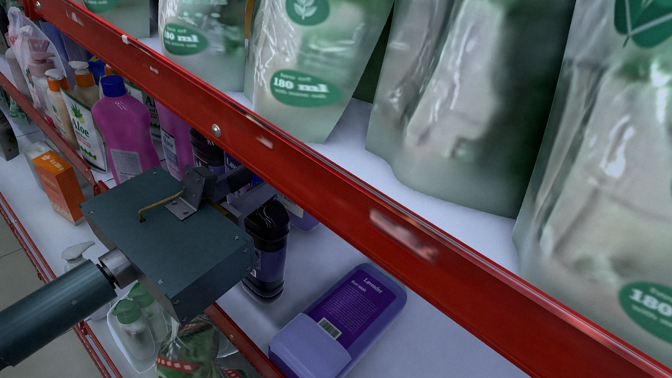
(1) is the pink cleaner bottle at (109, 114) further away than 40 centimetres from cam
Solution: Yes.
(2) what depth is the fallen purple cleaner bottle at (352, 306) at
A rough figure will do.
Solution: 50 centimetres.
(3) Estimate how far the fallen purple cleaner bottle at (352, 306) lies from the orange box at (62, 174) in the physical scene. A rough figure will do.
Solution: 86 centimetres.
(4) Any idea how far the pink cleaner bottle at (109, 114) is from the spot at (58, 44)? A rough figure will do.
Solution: 70 centimetres.
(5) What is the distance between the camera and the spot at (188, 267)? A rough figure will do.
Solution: 31 centimetres.
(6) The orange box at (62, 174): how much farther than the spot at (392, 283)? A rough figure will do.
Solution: 42 centimetres.
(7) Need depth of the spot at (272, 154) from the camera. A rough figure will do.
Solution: 27 centimetres.
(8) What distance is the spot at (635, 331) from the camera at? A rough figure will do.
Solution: 16 centimetres.
